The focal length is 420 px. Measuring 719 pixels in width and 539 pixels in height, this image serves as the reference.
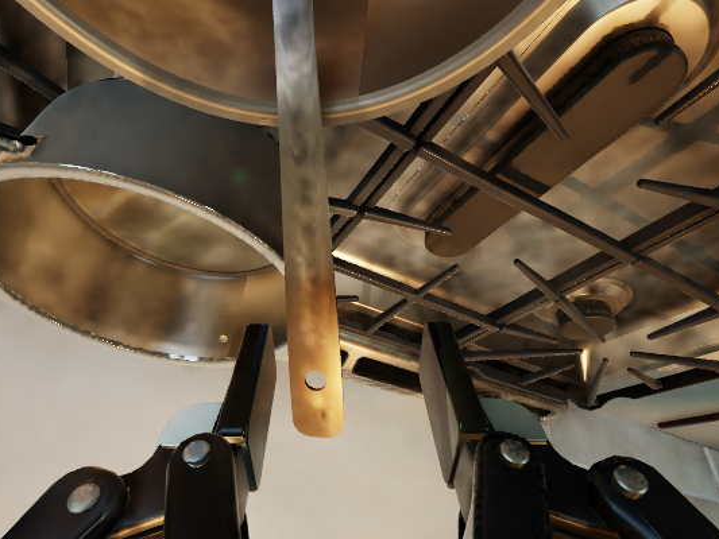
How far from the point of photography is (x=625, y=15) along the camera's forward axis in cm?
26.0

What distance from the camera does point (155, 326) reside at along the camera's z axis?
358mm

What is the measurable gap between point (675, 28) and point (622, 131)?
6.2 cm

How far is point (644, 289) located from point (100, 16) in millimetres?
576

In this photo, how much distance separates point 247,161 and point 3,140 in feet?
0.374

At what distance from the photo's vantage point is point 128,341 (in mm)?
342

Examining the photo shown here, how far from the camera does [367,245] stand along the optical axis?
0.477 m

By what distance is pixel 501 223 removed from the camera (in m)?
0.377

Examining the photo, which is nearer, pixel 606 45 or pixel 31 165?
pixel 31 165

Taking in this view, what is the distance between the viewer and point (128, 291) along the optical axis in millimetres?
358

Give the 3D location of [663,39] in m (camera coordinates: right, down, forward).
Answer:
(0.179, -0.136, 0.258)

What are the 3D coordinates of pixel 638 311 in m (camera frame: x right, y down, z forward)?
(0.354, 0.054, 0.553)

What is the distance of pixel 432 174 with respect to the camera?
0.376m

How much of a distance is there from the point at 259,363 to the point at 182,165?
0.143m

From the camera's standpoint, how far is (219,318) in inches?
14.61

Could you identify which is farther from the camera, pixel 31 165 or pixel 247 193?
pixel 247 193
